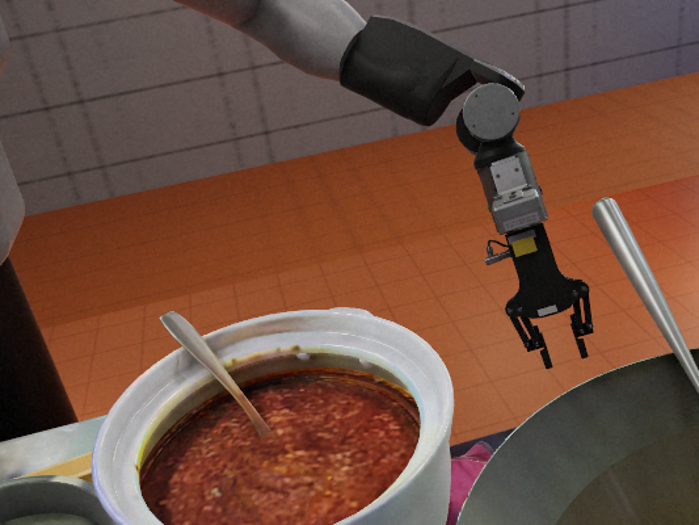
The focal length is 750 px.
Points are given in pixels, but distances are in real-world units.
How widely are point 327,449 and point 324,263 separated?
2.116 m

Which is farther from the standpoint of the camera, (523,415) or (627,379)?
(523,415)

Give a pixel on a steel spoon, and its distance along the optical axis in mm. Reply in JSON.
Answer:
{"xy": [188, 332], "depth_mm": 505}

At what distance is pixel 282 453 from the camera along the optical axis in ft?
1.494

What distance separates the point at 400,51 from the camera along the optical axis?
0.817 metres

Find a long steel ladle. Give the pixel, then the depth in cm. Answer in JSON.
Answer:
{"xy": [640, 278], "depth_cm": 57.6}

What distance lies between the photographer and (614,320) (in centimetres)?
201.6

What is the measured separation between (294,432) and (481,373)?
149.3 cm

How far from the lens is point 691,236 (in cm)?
234.5

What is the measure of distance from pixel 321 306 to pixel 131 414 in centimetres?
185.4

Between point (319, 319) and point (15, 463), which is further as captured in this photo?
point (15, 463)

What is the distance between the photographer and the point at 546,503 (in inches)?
19.32

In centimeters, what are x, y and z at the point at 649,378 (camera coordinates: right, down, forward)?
(22.3, 8.6, 54.9)

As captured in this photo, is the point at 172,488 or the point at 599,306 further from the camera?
the point at 599,306

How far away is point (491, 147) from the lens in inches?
30.76

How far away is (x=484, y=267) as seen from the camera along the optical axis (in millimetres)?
2376

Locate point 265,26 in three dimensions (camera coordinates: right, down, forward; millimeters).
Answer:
(-97, -272, 863)

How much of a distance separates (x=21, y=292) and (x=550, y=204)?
2.190 metres

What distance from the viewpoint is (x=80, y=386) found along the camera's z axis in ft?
6.994
